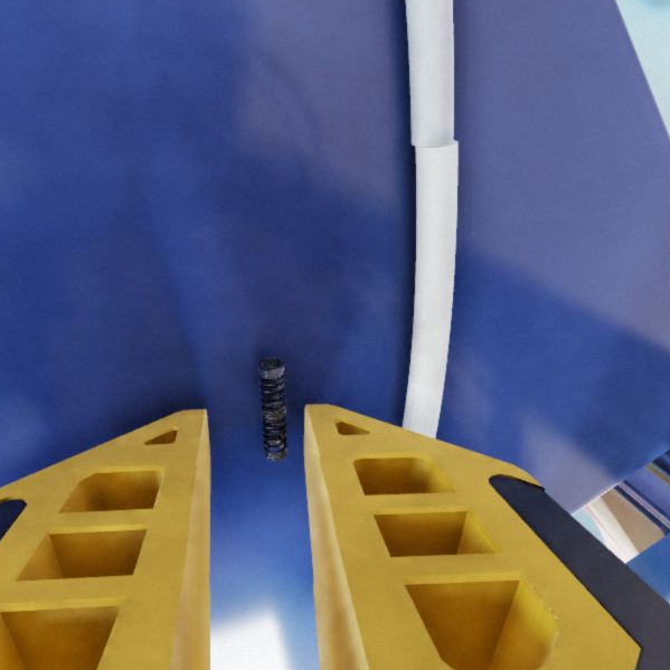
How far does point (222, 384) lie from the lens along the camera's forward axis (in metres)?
0.092

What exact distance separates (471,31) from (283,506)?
9.2 cm

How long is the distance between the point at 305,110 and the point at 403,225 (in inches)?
1.03

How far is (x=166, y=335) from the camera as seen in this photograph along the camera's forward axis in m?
0.084

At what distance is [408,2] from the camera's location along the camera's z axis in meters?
0.070

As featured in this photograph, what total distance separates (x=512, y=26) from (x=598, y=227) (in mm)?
42

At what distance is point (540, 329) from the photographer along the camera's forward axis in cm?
11.2

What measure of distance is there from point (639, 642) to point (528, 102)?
2.95 inches

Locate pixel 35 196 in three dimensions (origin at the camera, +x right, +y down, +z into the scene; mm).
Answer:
(-43, -20, 67)

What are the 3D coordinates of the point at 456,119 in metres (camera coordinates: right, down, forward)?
(0.019, -0.036, 0.085)

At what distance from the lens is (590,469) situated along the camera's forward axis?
137mm

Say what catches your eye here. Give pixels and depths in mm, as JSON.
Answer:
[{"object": "white cable", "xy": [437, 241], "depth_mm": 86}]

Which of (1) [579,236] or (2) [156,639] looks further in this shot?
(1) [579,236]

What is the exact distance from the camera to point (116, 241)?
0.074m

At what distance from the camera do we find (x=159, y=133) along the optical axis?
6.9 centimetres

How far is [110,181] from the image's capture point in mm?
70

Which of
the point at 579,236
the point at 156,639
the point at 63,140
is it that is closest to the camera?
the point at 156,639

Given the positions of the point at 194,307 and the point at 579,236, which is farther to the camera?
the point at 579,236
